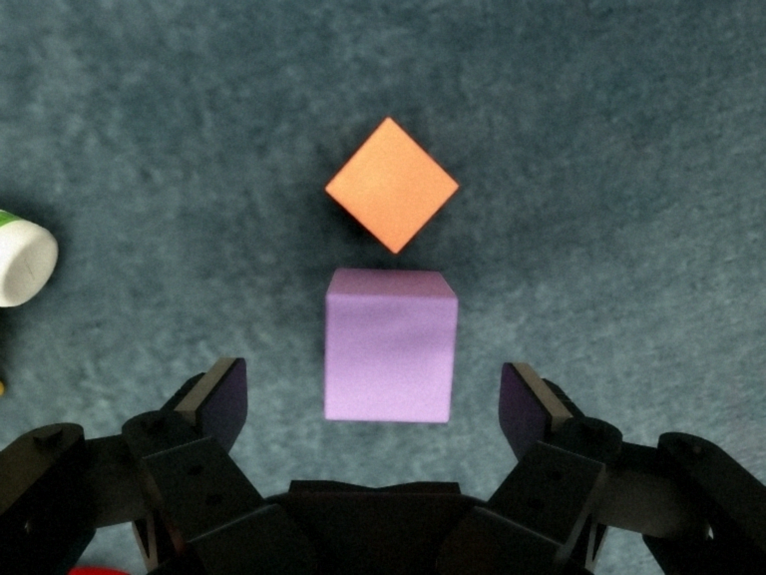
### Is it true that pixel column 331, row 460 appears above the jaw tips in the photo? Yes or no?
No

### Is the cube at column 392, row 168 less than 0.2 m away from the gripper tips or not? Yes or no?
Yes

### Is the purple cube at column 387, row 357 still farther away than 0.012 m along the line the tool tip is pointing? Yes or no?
Yes

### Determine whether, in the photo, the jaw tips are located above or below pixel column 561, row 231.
Below

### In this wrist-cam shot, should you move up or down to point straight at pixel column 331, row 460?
down

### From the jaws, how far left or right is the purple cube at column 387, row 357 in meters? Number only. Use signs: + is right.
0.005

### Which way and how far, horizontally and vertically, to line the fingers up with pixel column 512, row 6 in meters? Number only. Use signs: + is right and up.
0.059, 0.137

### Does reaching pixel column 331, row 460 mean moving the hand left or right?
left

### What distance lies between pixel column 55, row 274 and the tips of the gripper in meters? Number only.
0.170

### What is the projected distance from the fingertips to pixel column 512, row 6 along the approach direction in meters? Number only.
0.076

